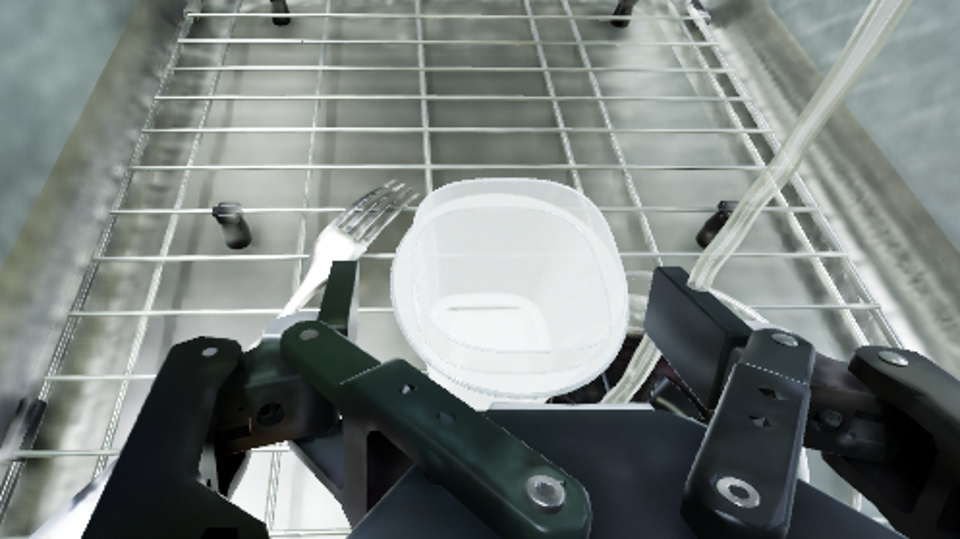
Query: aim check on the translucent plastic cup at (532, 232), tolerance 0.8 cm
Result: no
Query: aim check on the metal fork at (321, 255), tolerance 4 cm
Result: no
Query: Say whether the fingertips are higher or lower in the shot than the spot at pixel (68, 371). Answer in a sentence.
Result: In the shot, the fingertips appear higher than the spot at pixel (68, 371).
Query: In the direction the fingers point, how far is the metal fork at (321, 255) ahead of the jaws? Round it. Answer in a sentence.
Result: The approach depth from the fingertips to the metal fork at (321, 255) is about 2 in.
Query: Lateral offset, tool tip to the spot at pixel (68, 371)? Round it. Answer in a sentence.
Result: To line the gripper up with the spot at pixel (68, 371), it needs to move 6 in to the left.
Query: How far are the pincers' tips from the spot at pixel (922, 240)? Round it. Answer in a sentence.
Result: The distance separating the spot at pixel (922, 240) from the fingertips is 8 in.
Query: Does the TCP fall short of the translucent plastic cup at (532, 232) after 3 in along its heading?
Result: no
